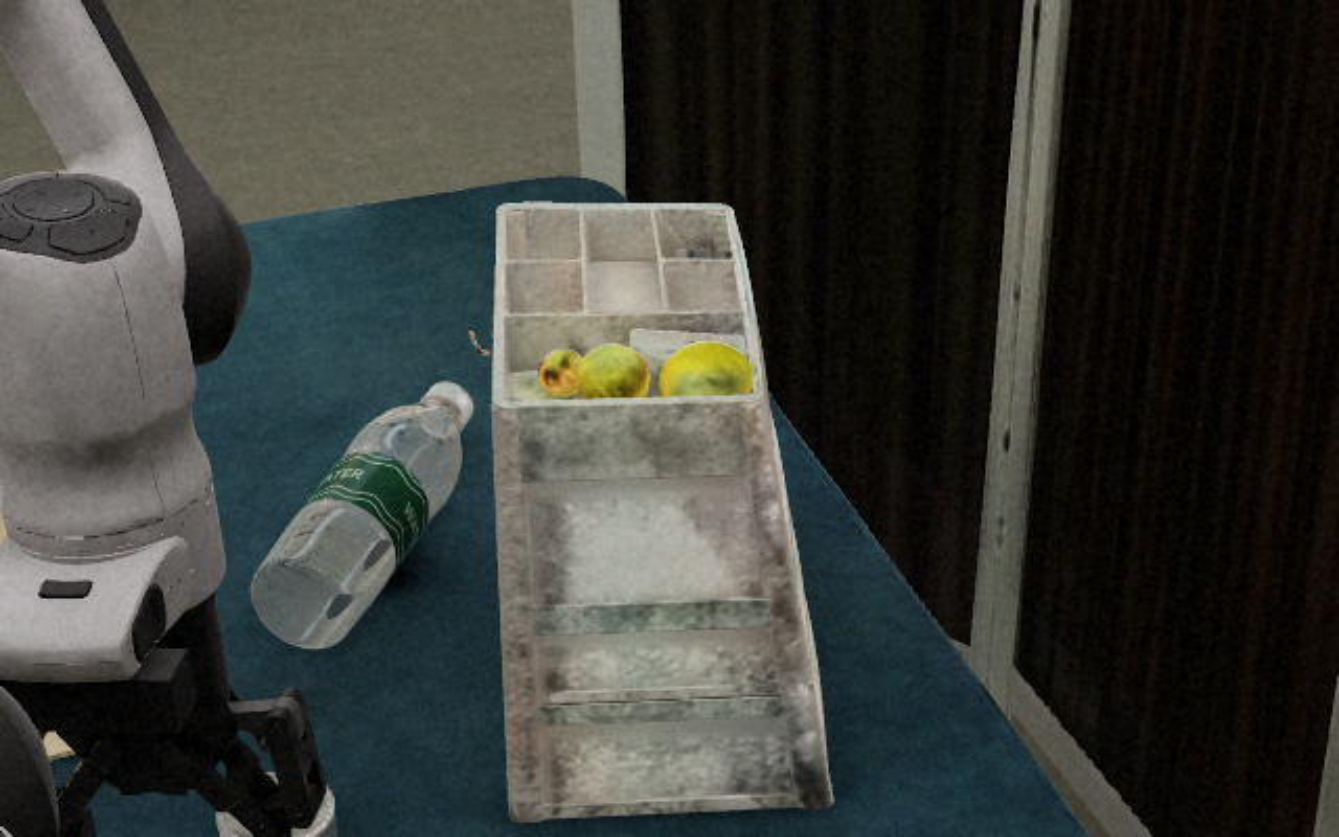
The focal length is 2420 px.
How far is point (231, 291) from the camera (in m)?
1.088
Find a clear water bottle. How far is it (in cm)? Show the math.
Position in the image: (371, 476)
Edge pixels: (318, 486), (407, 553)
Size in the image = √((407 − 318)² + (553 − 486)²) = 111 px
Actual size ≈ 6.4 cm
Depth = focal length × actual size / size in the image = 2420 × 6.4 / 111 = 139.5 cm
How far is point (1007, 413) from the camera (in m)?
2.238
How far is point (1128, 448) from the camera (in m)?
2.060
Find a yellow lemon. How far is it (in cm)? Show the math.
Position in the image: (681, 369)
Edge pixels: (661, 370), (750, 366)
Size in the image = √((750 − 661)² + (370 − 366)²) = 89 px
Actual size ≈ 4.1 cm
Depth = focal length × actual size / size in the image = 2420 × 4.1 / 89 = 111.5 cm
